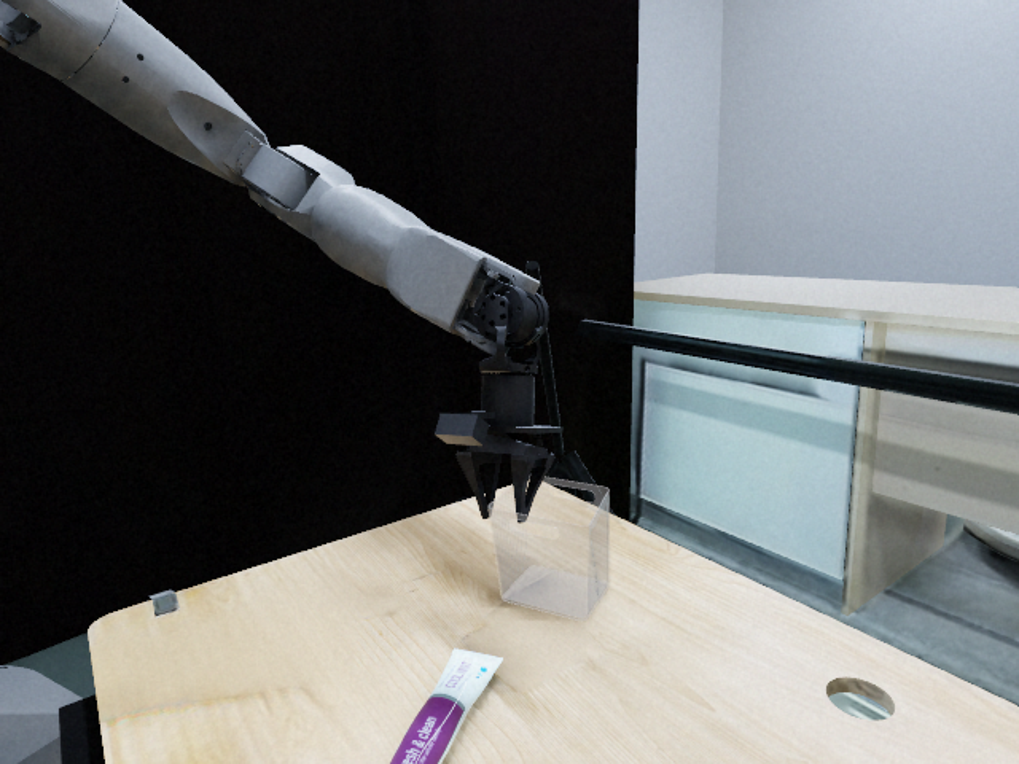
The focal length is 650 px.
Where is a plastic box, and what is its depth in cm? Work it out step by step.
Position in the image: (562, 541)
Edge pixels: (493, 548), (609, 548)
Apparent size = 609 - 493 = 116 px
True size ≈ 12.2 cm
Distance = focal length × true size / apparent size = 650 × 12.2 / 116 = 68.4 cm
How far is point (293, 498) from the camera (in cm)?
191.8
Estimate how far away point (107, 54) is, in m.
0.713
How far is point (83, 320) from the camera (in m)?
1.597
